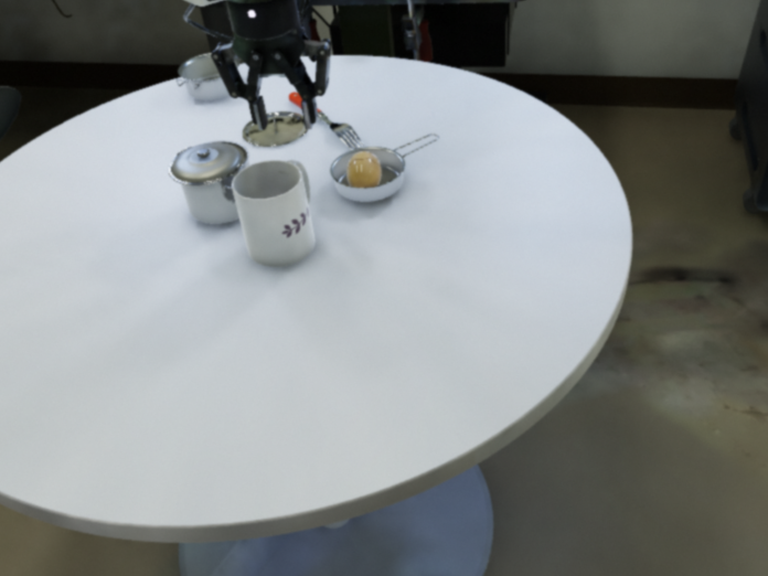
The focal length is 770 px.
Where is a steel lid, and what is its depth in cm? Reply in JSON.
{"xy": [206, 159], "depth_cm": 94.9}
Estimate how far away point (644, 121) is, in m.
2.470
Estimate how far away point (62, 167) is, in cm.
112.1
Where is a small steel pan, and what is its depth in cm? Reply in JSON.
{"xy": [393, 171], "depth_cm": 103.7}
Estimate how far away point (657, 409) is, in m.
1.625
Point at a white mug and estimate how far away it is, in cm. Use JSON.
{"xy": [276, 232], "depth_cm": 87.4}
